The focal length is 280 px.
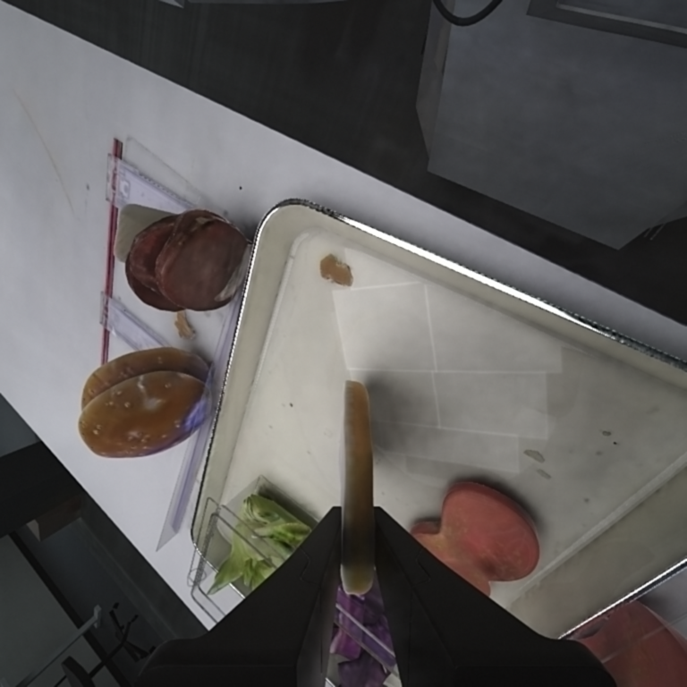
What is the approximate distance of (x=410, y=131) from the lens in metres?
0.795

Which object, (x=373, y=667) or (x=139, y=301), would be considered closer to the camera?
(x=373, y=667)

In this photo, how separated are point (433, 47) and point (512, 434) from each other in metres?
0.651

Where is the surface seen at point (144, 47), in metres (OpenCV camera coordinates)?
(-0.789, -1.172, 1.113)

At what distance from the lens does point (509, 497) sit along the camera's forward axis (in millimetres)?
168

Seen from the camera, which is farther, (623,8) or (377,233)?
(623,8)

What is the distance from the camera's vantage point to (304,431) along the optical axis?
0.740 ft

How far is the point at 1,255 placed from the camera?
0.392m

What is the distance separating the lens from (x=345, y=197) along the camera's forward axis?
169mm

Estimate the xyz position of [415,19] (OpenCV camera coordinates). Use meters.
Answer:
(0.187, -0.843, 0.730)

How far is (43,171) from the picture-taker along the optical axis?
0.980ft

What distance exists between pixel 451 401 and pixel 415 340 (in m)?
0.042

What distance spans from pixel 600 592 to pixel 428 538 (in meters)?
0.085

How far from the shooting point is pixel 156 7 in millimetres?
1047

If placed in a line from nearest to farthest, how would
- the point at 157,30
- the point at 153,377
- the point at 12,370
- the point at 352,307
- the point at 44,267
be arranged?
the point at 352,307 → the point at 153,377 → the point at 44,267 → the point at 12,370 → the point at 157,30

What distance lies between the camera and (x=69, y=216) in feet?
0.978

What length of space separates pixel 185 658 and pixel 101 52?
0.375 metres
